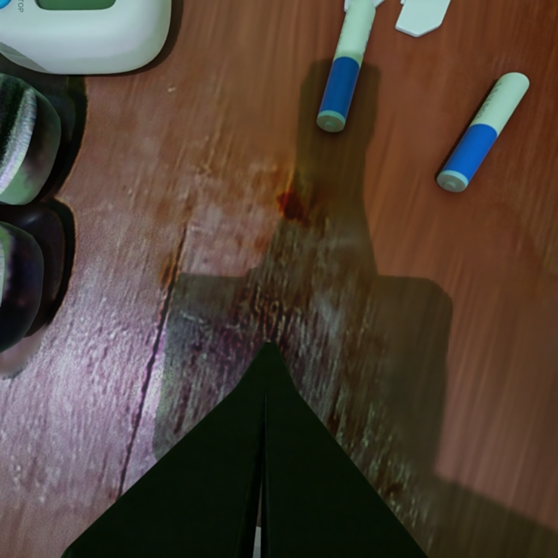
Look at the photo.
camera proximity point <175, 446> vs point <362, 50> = Point <175, 446>
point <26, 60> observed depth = 4.0in
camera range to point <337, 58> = 4.1in
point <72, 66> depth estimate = 4.1in
